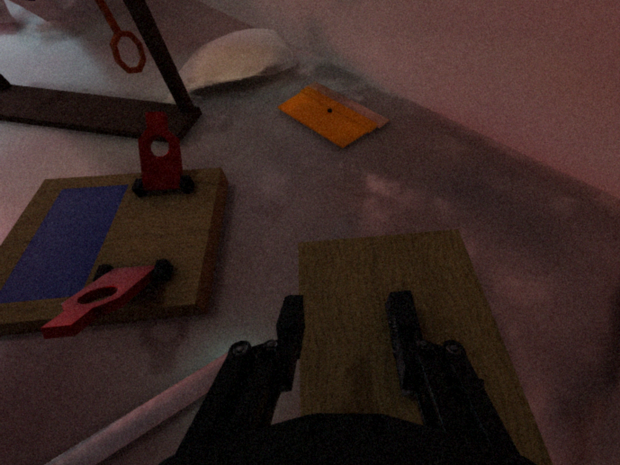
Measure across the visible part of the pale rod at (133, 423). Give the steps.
Actual span ≈ 2.2 cm
Endpoints: (127, 413), (141, 435)
Span in the image = √((141 - 127)² + (435 - 413)²) = 26 px
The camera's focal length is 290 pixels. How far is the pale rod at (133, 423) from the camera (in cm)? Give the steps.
Distance = focal length · actual span / span in the image = 290 · 2.2 / 26 = 24.5 cm
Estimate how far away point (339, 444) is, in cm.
6.9
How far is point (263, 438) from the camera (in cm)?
7.0
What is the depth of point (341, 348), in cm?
18.7
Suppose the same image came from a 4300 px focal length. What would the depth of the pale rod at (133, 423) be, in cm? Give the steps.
Distance = focal length · actual span / span in the image = 4300 · 2.2 / 26 = 363.8 cm
